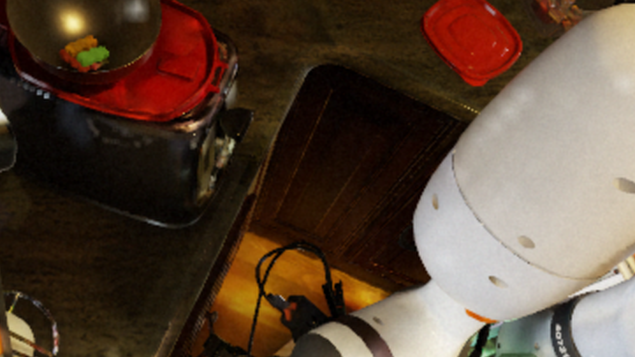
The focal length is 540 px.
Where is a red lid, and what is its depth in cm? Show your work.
Pixel: (481, 30)
Endpoints: (437, 1), (505, 70)
Span in pixels = √((505 - 437)² + (70 - 1)²) = 97 px
Physical span ≈ 15.9 cm
Depth = focal length × physical span / span in pixels = 540 × 15.9 / 97 = 88.5 cm
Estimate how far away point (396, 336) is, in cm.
48.2
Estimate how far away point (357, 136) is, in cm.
102.2
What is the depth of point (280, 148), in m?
1.154
